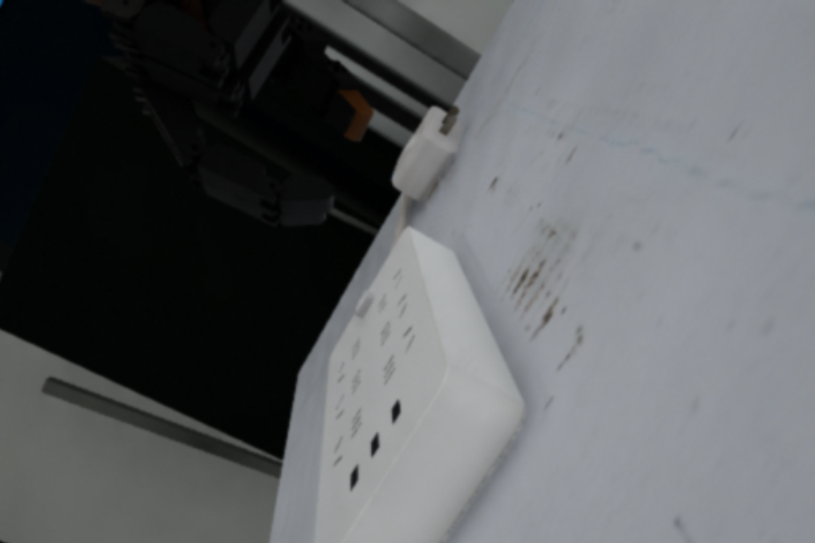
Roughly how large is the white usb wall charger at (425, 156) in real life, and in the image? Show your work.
Physical size ≈ 7.0 cm
Edges: (403, 192), (457, 107)
Apparent size = √((457 − 403)² + (192 − 107)²) = 101 px
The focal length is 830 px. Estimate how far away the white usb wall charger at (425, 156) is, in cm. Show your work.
Distance = focal length × physical size ÷ apparent size = 830 × 7.0 ÷ 101 = 57.5 cm
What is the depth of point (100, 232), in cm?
209.6
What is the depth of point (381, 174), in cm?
217.4
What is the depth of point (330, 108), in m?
0.603
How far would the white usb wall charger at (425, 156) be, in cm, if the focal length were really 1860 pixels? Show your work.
Distance = focal length × physical size ÷ apparent size = 1860 × 7.0 ÷ 101 = 128.9 cm
